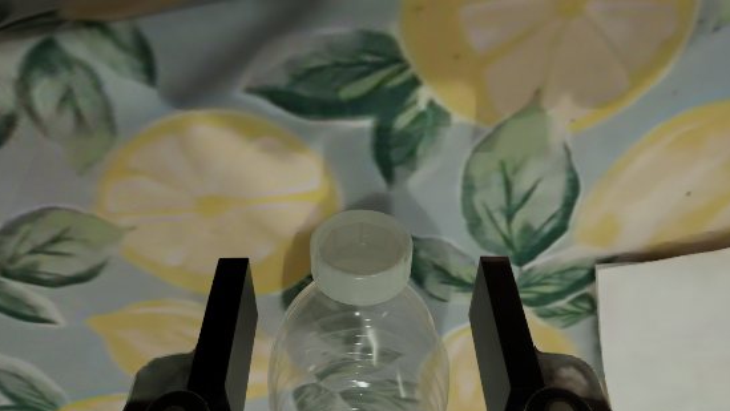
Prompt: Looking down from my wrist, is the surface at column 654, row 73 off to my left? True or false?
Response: False

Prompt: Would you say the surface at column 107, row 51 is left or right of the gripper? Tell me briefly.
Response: Left, I think.

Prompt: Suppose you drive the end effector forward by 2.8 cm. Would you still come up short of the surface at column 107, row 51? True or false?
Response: True

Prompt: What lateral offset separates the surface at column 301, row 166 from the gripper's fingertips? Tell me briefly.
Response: 1.8 cm to the left, roughly.

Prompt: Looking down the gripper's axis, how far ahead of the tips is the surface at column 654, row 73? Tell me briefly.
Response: 4.5 cm.

